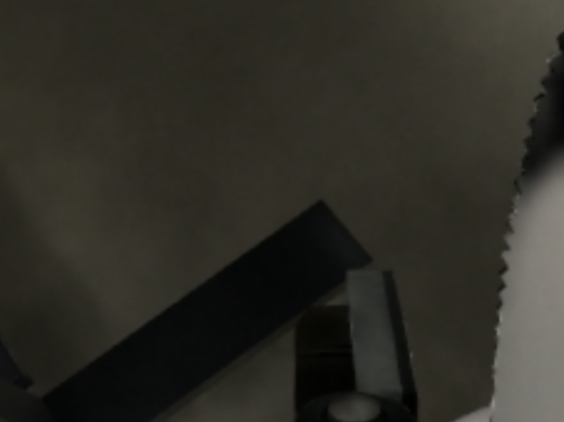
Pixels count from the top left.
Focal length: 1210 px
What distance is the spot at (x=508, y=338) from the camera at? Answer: Depth: 16.9 centimetres.
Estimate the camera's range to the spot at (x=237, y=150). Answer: 107.2 centimetres.
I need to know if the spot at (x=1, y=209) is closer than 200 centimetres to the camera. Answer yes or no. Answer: yes
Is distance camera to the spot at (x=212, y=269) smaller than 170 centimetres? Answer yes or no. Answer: yes
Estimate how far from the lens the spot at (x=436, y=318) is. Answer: Roughly 102.5 centimetres.
